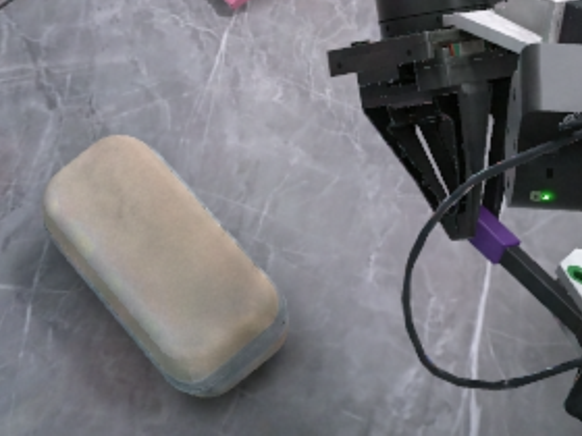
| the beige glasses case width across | 0.08 metres |
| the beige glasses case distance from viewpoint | 1.95 metres |
